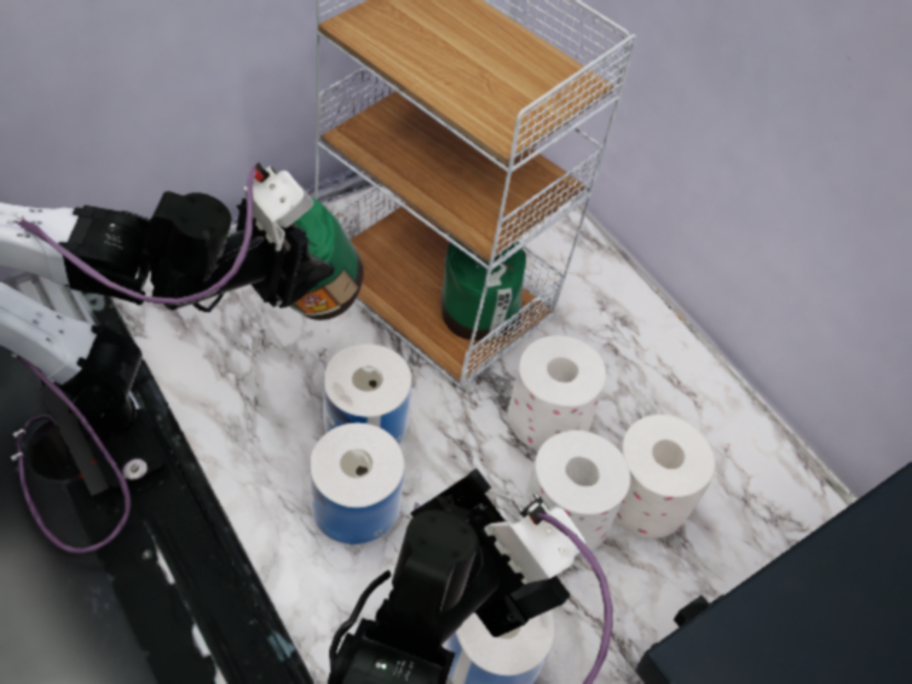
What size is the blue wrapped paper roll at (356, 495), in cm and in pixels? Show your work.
True span ≈ 14.6 cm
Edge pixels: (356, 423), (356, 543)
Apparent span = 543 - 423 = 120 px
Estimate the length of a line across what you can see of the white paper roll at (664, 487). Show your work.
True span ≈ 15.3 cm
Edge pixels: (662, 536), (669, 416)
Apparent span = √((669 - 662)² + (536 - 416)²) = 120 px
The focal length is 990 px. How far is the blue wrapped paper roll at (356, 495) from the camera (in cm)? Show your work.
Distance from the camera = focal length × true span / apparent span = 990 × 14.6 / 120 = 120.5 cm
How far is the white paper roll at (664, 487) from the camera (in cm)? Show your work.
Distance from the camera = focal length × true span / apparent span = 990 × 15.3 / 120 = 126.2 cm
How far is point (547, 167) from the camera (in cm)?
125.7
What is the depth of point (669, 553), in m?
1.23
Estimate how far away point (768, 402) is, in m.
1.39
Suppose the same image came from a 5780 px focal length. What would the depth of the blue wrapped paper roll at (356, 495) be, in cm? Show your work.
Distance from the camera = focal length × true span / apparent span = 5780 × 14.6 / 120 = 703.2 cm
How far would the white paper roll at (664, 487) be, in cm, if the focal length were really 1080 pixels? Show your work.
Distance from the camera = focal length × true span / apparent span = 1080 × 15.3 / 120 = 137.7 cm
